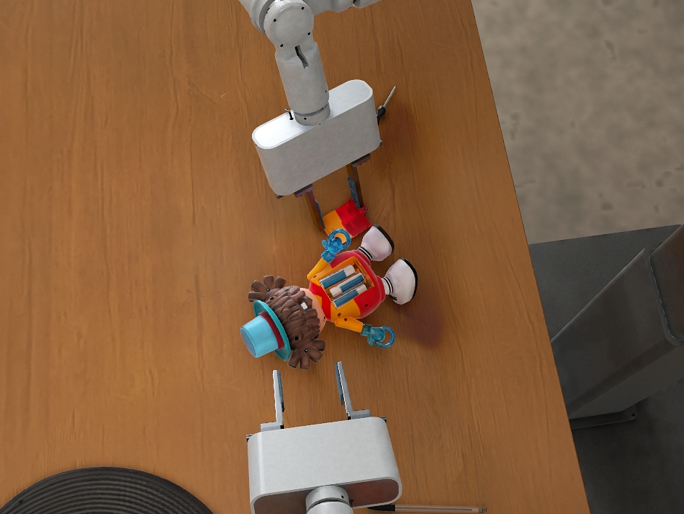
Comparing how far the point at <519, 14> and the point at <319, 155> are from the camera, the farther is the point at <519, 14>.
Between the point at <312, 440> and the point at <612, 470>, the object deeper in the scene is the point at <612, 470>.
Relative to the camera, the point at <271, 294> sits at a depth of 118.0 cm.
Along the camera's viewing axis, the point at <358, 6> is 109.7 cm out.
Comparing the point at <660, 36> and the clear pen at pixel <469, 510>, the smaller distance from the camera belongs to the clear pen at pixel <469, 510>.
